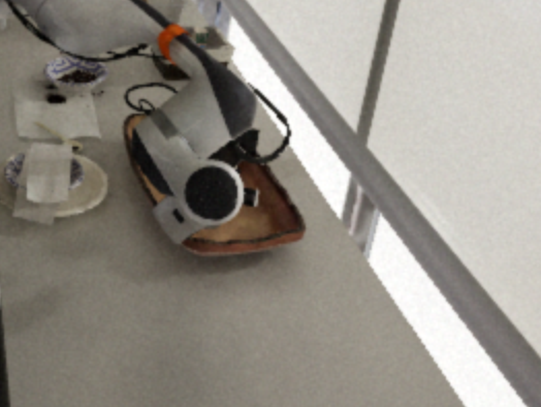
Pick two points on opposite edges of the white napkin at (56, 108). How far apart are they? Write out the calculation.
Real size ≈ 17.7 cm
Opposite edges: (14, 108), (94, 108)
Apparent size = 94 − 14 = 80 px
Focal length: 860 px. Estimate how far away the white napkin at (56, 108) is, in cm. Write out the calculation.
Depth = focal length × real size ÷ apparent size = 860 × 17.7 ÷ 80 = 190.3 cm
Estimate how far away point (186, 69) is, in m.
1.177
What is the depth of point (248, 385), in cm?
124.2
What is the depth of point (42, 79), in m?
2.045
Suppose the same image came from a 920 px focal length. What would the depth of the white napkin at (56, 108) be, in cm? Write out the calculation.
Depth = focal length × real size ÷ apparent size = 920 × 17.7 ÷ 80 = 203.6 cm
